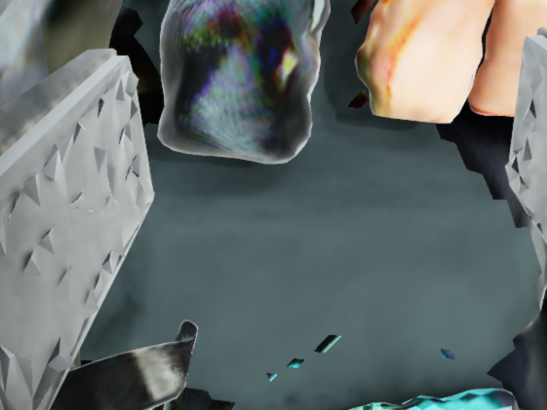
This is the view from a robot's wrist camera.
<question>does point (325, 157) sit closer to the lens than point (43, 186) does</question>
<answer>No</answer>
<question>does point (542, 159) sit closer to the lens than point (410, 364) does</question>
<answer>Yes</answer>
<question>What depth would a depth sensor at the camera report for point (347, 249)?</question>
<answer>31.8 cm or so.</answer>
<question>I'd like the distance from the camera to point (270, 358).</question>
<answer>35.0 cm, roughly.</answer>
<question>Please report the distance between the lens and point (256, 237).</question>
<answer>I'd say 31.7 cm.</answer>
